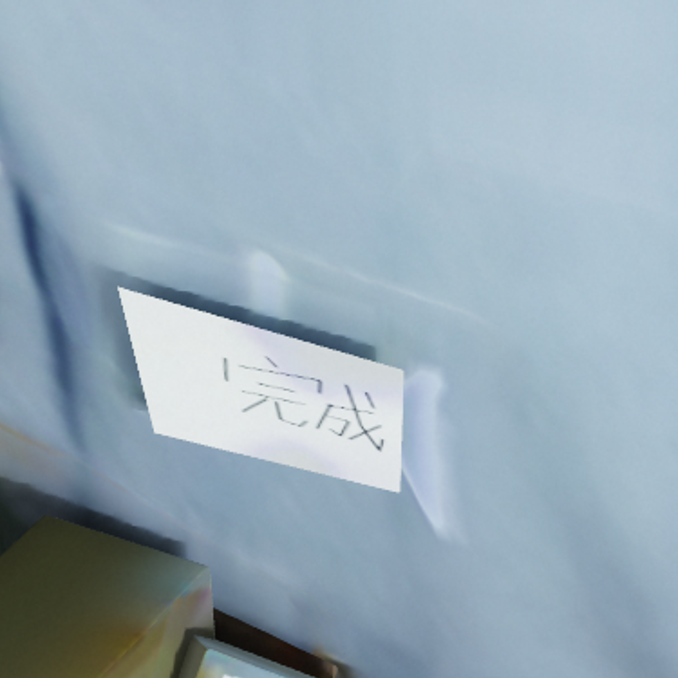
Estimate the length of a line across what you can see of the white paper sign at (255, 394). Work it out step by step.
Real span ≈ 15.1 cm
Edges: (135, 359), (401, 437)
Apparent span = √((401 − 135)² + (437 − 359)²) = 277 px
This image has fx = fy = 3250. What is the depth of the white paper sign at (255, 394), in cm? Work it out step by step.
Distance = focal length × real span ÷ apparent span = 3250 × 15.1 ÷ 277 = 177.2 cm
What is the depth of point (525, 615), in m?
1.849
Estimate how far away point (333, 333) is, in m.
1.692
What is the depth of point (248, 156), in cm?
156.3
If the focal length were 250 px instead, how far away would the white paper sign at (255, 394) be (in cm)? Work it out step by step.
Distance = focal length × real span ÷ apparent span = 250 × 15.1 ÷ 277 = 13.6 cm
